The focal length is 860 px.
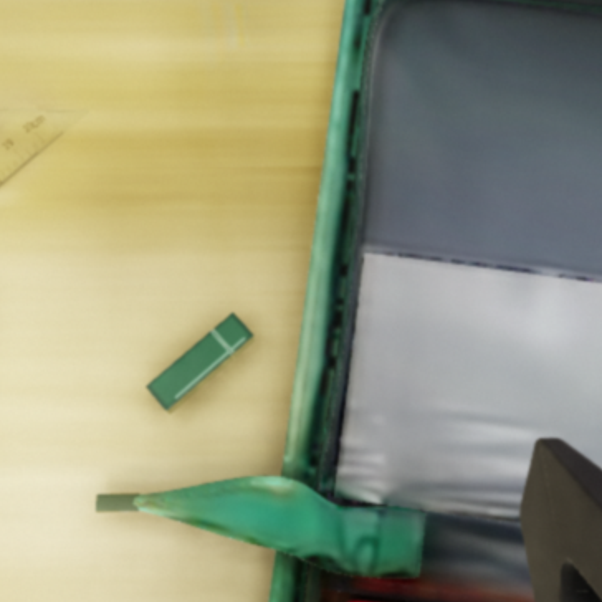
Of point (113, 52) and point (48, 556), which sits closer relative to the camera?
point (48, 556)

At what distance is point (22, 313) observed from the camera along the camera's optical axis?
30.6cm

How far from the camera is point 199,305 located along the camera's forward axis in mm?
306

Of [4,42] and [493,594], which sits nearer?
[493,594]

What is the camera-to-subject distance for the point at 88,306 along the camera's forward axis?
1.005 feet

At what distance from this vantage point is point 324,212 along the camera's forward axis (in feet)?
0.937

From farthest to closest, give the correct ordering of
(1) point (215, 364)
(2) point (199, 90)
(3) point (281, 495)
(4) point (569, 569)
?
(2) point (199, 90), (1) point (215, 364), (3) point (281, 495), (4) point (569, 569)

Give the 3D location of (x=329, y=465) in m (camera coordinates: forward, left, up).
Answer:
(0.282, -0.009, -0.053)

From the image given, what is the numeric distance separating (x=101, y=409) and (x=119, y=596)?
60 millimetres

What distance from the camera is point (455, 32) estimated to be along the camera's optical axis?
0.287m

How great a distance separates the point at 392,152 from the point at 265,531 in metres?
0.129

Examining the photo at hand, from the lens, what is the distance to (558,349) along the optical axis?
27.9 cm

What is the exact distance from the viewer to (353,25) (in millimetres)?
289

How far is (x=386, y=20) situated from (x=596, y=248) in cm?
10.4

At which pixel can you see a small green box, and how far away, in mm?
[177, 391], 289 mm

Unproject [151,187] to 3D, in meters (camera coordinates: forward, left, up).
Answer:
(0.319, 0.056, 0.042)

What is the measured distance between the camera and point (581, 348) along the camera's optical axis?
0.279 meters

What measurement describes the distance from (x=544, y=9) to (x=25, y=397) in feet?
0.725
